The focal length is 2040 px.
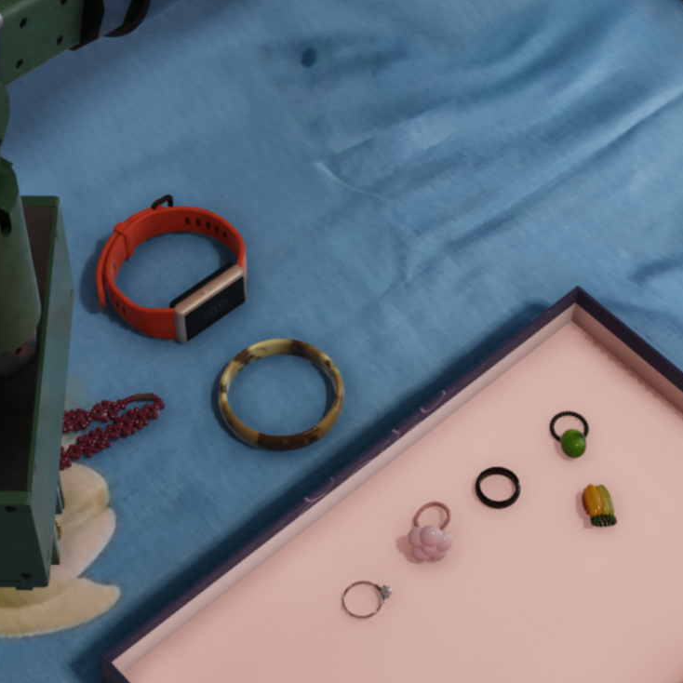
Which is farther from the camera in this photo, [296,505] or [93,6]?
[296,505]

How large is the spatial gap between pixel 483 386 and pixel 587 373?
0.054 metres

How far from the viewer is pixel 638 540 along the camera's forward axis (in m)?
0.970

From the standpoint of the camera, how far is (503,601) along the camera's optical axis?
95.1 cm

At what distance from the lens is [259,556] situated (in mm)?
952

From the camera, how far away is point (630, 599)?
0.952 meters

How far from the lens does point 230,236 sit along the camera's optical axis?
1052mm

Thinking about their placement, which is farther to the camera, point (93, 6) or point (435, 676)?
point (435, 676)

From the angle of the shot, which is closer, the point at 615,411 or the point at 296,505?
the point at 296,505

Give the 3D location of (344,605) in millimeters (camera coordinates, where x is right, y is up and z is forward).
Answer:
(2, -122, 946)

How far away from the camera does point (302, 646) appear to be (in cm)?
93.7

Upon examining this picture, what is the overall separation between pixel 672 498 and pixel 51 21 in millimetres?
388

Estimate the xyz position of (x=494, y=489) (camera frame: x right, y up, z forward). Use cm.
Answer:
(7.4, -7.2, 98.5)

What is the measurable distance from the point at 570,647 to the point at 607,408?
13.2cm

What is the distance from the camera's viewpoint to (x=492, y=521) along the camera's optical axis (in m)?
0.975

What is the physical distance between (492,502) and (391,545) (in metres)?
0.053

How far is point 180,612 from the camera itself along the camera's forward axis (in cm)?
92.8
